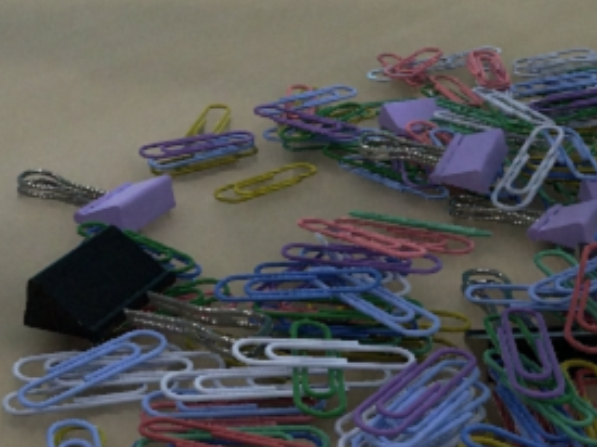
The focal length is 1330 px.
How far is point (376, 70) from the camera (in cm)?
35.6
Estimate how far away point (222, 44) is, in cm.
39.2
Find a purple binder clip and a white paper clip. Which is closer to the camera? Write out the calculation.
Purple binder clip: at (153, 202), depth ≈ 27.5 cm
White paper clip: at (298, 341), depth ≈ 20.9 cm
Depths: 20.9 < 27.5
Answer: white paper clip
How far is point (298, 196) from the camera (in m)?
0.288
